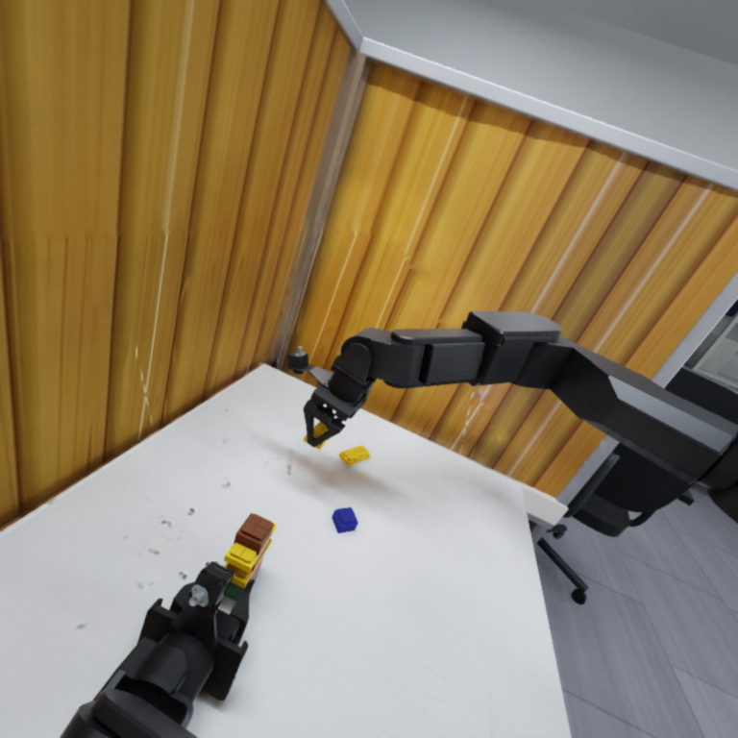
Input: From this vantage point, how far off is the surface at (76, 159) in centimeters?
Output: Approximately 34.2 cm.
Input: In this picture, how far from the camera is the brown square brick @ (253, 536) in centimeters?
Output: Approximately 40.7 cm.
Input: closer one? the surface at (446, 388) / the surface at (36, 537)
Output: The surface at (36, 537).
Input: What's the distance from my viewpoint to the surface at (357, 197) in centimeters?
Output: Approximately 85.7 cm.
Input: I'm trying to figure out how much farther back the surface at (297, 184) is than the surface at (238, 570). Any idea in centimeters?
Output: Approximately 34.5 cm.
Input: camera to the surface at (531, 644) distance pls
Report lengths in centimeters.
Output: Approximately 54.3 cm.
